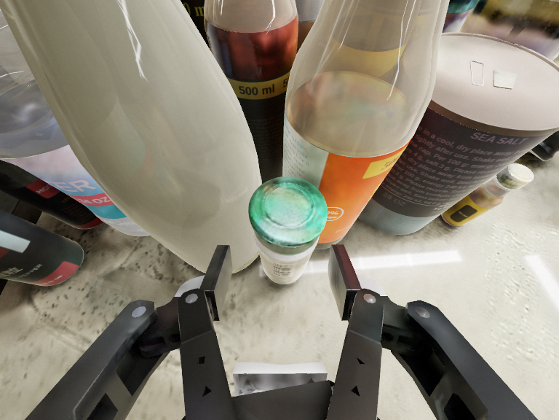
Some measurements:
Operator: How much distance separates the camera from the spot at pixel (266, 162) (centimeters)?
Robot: 21.4 centimeters
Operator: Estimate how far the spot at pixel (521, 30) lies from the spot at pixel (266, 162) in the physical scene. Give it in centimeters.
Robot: 19.6 centimeters
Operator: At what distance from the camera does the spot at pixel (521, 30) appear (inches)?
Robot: 5.5 inches
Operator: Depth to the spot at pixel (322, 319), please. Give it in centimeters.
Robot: 18.6 centimeters
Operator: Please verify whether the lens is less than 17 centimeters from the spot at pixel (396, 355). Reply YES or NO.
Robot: YES
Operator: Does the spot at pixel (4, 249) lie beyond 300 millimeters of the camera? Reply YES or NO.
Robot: NO
